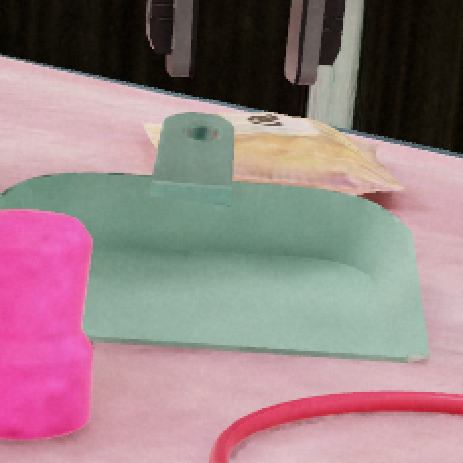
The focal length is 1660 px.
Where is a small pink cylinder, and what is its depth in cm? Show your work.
Pixel: (6, 343)
Endpoints: (19, 209), (19, 438)
Size in the image = 438 - 209 = 229 px
Actual size: about 5.2 cm
Depth = focal length * actual size / size in the image = 1660 * 5.2 / 229 = 37.7 cm
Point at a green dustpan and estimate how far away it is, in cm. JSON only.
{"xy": [261, 286], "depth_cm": 54.2}
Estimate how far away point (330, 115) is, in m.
1.719
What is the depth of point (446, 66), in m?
1.597
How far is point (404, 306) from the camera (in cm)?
51.6
